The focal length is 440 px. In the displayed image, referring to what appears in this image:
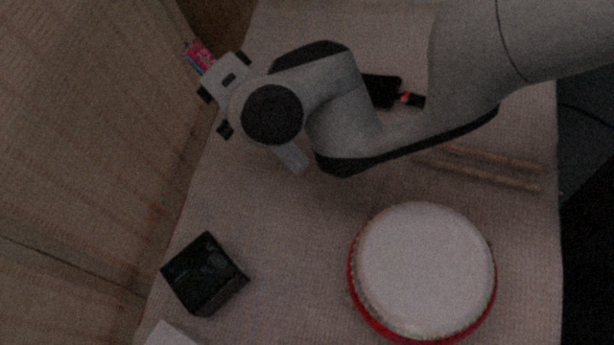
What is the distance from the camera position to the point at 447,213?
0.70m

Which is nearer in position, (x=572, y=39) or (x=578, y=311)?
(x=572, y=39)

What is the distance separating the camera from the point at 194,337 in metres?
0.79

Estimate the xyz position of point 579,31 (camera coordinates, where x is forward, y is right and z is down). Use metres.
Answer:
(0.314, 0.194, -0.101)

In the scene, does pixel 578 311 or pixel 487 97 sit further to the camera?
pixel 578 311

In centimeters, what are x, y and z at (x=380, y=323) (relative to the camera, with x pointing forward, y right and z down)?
(66.6, 11.0, 22.7)

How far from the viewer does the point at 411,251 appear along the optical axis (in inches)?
27.03

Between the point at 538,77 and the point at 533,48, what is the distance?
0.111 feet

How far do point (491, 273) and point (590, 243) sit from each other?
1.508 feet

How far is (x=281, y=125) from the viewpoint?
496 mm

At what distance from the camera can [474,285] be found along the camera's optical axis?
65.2cm

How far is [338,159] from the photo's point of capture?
0.56 m

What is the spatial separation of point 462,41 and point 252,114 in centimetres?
23.0

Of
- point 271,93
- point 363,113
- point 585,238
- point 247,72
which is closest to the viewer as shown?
point 271,93

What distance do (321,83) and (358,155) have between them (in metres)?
0.10

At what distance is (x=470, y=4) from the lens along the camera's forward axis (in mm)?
362

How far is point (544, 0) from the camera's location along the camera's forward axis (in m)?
0.32
